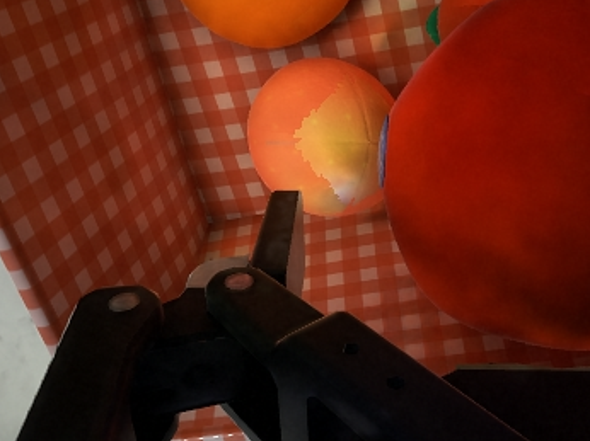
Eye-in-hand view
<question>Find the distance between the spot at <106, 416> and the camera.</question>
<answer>0.088 m.</answer>
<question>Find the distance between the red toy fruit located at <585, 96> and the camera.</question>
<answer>0.117 m.</answer>
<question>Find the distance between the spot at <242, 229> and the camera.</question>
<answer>0.238 m.</answer>
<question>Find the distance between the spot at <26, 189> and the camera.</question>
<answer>0.160 m.</answer>
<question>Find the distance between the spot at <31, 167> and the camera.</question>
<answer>0.162 m.</answer>
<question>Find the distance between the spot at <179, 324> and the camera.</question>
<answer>0.114 m.</answer>
